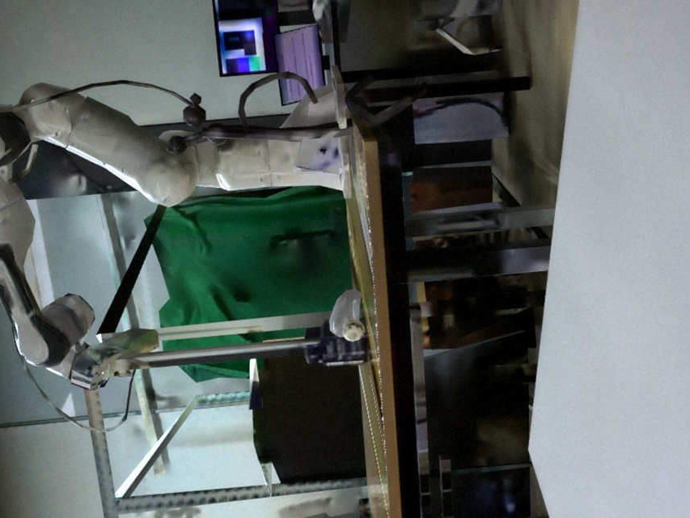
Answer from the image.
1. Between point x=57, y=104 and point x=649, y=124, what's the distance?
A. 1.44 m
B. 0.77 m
A
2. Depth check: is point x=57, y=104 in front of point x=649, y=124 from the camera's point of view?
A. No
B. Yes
A
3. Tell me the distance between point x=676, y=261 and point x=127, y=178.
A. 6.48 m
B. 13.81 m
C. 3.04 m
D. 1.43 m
D
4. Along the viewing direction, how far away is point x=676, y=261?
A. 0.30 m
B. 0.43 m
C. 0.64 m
B
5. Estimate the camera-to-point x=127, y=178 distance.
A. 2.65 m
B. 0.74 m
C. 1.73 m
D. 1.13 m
C
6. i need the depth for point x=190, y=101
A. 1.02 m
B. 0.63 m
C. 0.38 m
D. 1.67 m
D
